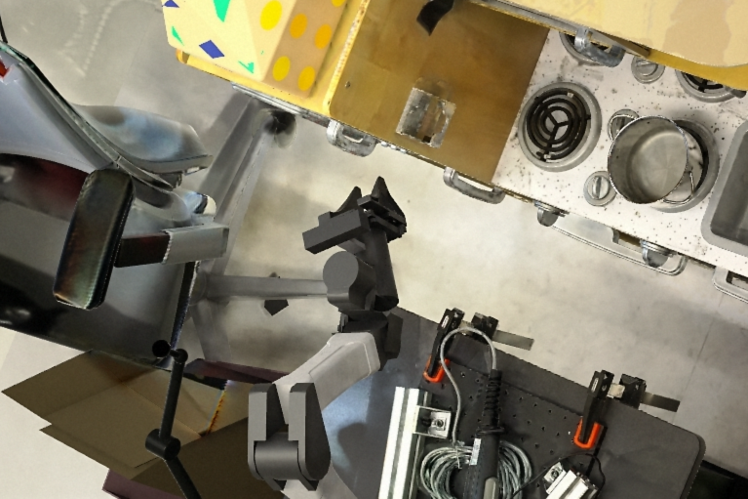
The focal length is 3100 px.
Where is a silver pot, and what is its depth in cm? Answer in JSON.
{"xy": [664, 157], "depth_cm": 442.6}
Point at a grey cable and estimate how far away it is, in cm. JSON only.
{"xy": [430, 456], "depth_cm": 436.6}
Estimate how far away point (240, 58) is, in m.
4.178
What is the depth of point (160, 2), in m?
5.732
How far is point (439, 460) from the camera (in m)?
4.348
